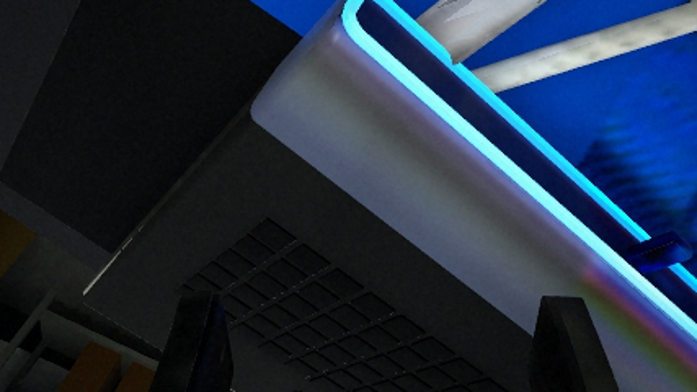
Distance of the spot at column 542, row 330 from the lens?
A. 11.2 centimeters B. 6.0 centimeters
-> A.
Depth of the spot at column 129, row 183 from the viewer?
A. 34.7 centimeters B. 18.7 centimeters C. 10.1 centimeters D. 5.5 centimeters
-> A.
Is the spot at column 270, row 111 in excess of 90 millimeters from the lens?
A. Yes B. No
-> A.
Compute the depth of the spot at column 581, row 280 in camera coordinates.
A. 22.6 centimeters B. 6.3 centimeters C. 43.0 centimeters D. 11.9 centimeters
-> A.
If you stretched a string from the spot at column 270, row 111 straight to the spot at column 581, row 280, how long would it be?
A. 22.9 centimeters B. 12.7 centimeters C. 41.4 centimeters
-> B.
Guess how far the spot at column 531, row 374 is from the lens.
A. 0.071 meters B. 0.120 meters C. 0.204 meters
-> B.
